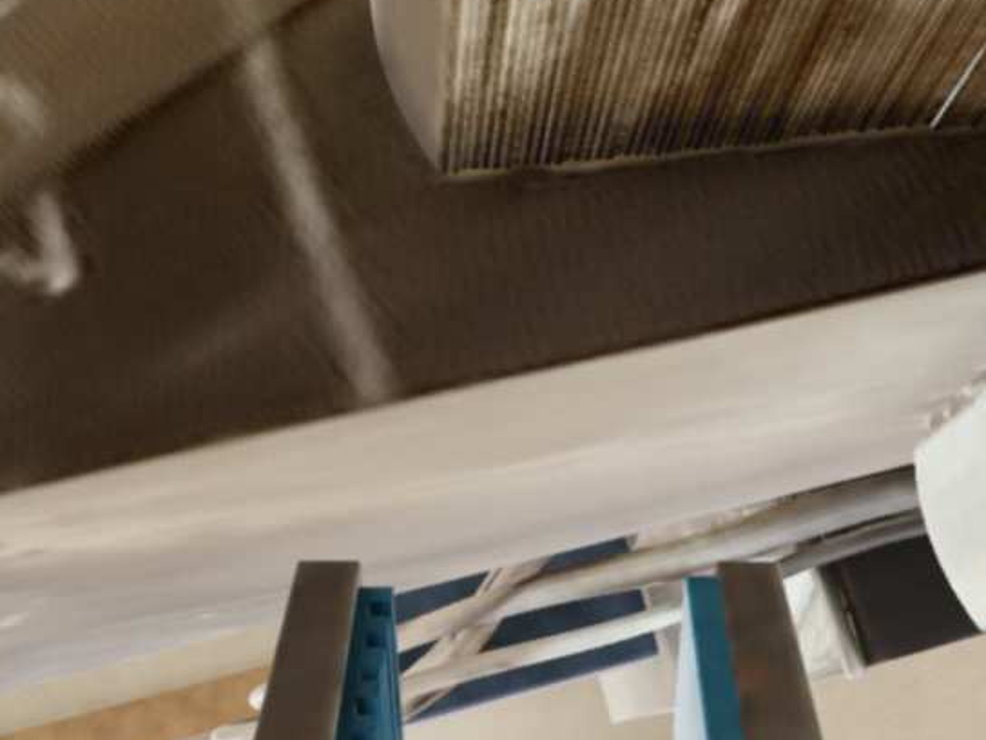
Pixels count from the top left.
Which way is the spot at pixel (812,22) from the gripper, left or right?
right

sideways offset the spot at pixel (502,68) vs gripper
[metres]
0.007 metres left

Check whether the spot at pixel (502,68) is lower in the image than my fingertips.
no

